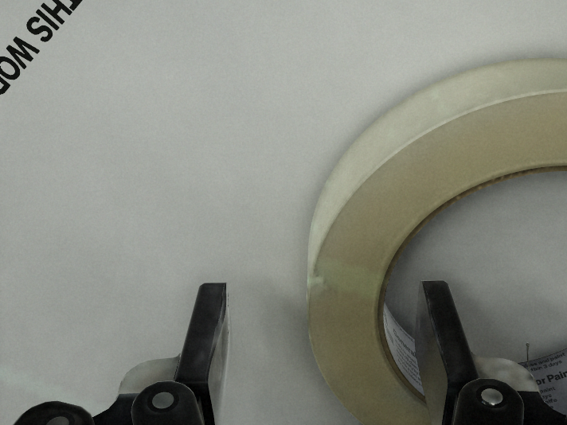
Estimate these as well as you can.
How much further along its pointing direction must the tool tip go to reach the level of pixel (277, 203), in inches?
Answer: 0.8 in
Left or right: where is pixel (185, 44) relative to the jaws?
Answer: left
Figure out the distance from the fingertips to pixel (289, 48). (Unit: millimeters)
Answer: 66 mm
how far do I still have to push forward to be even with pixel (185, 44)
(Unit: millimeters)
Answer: 20 mm
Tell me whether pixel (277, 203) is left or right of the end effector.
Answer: left
